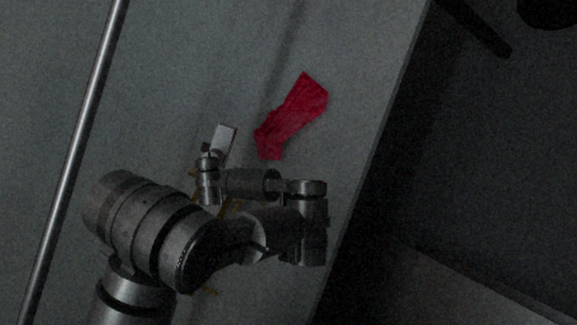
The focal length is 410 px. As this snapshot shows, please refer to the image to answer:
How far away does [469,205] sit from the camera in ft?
5.497

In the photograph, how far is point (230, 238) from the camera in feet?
1.533

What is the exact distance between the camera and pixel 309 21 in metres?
1.345

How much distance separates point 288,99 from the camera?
51.93 inches

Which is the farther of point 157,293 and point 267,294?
point 267,294

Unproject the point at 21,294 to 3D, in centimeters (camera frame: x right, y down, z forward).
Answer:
(-96.4, 47.6, 141.2)

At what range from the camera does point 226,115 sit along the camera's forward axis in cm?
157.5

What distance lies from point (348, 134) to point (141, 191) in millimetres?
821

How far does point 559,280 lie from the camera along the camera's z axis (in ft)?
4.822

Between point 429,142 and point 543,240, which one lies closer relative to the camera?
point 543,240

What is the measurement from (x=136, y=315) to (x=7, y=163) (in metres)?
1.119

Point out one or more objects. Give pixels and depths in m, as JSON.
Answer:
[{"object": "towel", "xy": [305, 106], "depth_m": 1.286}]

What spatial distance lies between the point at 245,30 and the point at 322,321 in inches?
54.98

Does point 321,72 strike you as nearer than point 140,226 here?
No

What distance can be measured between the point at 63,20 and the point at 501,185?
163.1 cm

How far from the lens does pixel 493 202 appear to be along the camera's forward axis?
1.624m

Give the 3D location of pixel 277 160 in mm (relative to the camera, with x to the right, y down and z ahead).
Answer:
(-42, -11, 1346)

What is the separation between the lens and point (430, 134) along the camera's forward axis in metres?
1.812
